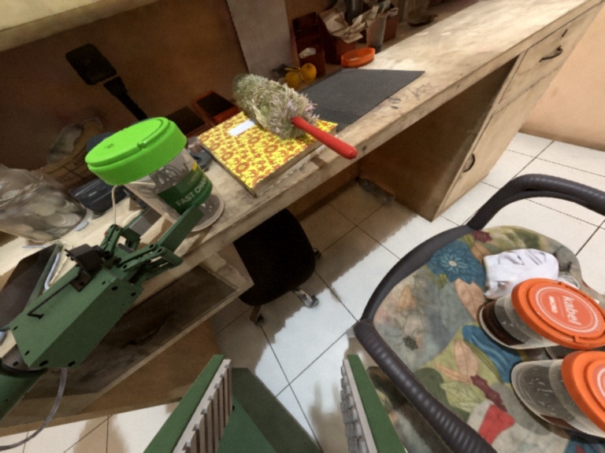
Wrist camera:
Q: What depth does the camera see the desk drawer at <573, 31> at?
a) 110.5 centimeters
b) 192.0 centimeters
c) 63.5 centimeters
A: c)
Q: Between the desk drawer at <573, 31> and the yellow patterned notebook at <241, 151>, how far is it?
a) 256.9 centimeters
b) 118.9 centimeters
A: b)
Q: Checking: how far is the yellow patterned notebook at <241, 151> from my camera right now?
a) 20.8 centimeters
b) 40.2 centimeters
A: b)
Q: What is the distance between the spot at <450, 355> and the orange dish at <358, 61>, measured point to point?
a) 86.8 centimeters
b) 40.6 centimeters
A: a)
Q: please estimate depth for the orange dish at <358, 61>
a) 62.1 centimeters
b) 43.2 centimeters
A: a)
Q: What distance separates the spot at <600, 329> from the camera?
a) 6.5 centimeters
b) 28.3 centimeters
c) 13.5 centimeters
d) 59.0 centimeters
A: b)
